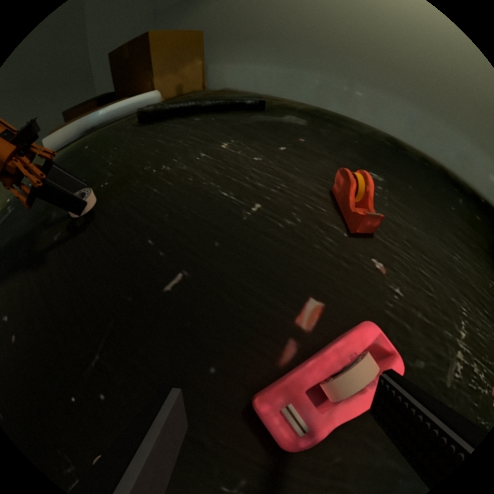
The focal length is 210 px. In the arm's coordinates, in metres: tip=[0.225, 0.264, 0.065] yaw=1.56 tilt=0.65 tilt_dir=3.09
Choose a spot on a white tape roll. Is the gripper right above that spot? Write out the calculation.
White tape roll: pixel (337, 385)
Going straight down, the gripper lands at: (267, 392)
Gap right in the picture ≈ 0.043 m
Gap up in the picture ≈ -0.001 m
Picture right, in the arm's axes = (cos(yaw), sin(yaw)) = (cos(1.56), sin(1.56)) = (0.011, 1.000)
Picture up, in the arm's axes = (-sin(yaw), cos(yaw)) = (-1.000, 0.011)
Move = gap right × picture right + gap up × picture up = 0.043 × (0.011, 1.000) + (-0.001) × (-1.000, 0.011) = (0.001, 0.043) m
Goal = tip + move = (0.225, 0.264) + (0.001, 0.043) = (0.226, 0.307) m
Distance to move = √(0.001² + 0.043²) = 0.043 m
Lined up (within 0.02 m)? 0.043 ≥ 0.02, so no
